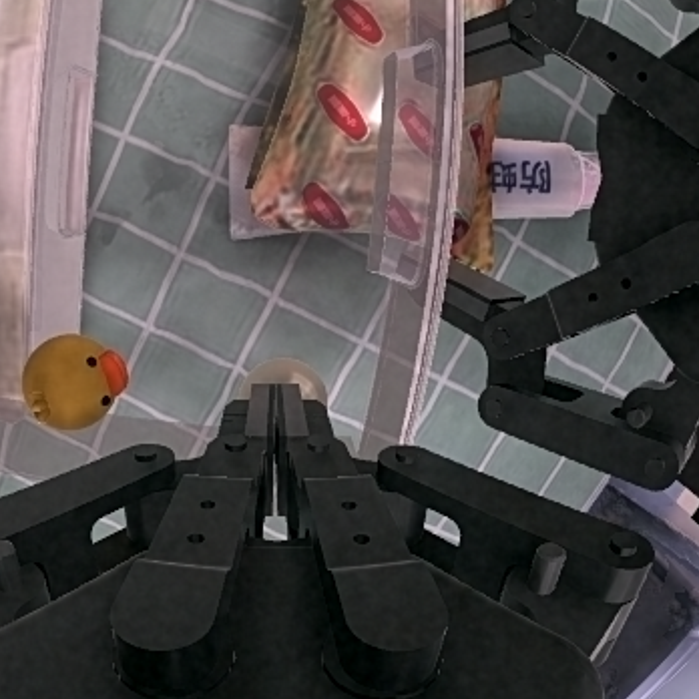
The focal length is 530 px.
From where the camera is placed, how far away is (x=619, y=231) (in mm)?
113

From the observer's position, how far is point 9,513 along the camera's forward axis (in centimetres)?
7.5

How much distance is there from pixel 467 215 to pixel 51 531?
17.1 cm

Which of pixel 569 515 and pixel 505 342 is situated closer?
pixel 569 515

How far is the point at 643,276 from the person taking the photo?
105 mm

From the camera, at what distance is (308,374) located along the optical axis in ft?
0.536

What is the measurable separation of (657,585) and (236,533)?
0.498 m

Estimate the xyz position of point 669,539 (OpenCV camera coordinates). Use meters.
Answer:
(0.343, 0.204, 0.475)

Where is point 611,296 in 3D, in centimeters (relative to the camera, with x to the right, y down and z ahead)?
(6.0, -1.0, 11.2)

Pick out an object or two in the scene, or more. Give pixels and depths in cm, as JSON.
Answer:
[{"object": "yellow chick", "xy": [77, 394], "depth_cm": 14.3}]

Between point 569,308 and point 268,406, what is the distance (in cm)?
7.8

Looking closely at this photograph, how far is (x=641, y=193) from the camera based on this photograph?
4.24 inches

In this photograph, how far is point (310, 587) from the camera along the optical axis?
0.235 ft

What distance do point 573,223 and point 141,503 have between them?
0.243 m

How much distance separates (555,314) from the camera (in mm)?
124

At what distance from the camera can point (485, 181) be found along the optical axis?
20.3cm

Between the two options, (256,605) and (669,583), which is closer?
(256,605)

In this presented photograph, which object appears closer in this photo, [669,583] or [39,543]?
[39,543]
